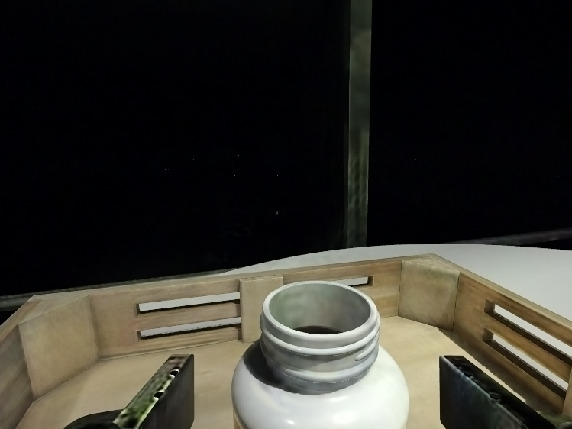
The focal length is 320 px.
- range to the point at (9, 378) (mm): 166
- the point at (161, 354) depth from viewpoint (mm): 226
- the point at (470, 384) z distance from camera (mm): 85
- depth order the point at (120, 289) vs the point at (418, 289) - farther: point at (418, 289)
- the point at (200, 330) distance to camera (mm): 238
